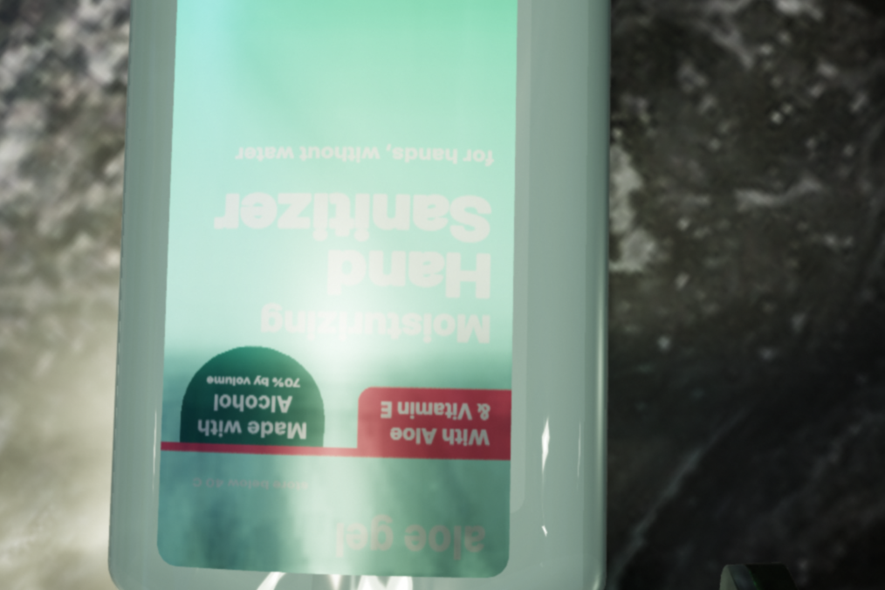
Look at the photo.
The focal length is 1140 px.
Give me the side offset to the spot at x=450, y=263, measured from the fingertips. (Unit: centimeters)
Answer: 1.3 cm right
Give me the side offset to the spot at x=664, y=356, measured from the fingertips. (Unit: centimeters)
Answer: 5.3 cm right
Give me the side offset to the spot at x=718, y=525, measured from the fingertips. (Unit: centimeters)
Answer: 6.2 cm right
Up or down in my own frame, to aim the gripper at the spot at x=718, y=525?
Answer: down
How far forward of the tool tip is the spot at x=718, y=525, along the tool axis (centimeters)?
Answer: ~4.3 cm
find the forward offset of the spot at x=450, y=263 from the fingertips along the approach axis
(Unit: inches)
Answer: ~1.1 in
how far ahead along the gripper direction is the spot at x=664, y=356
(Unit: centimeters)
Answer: ~5.8 cm
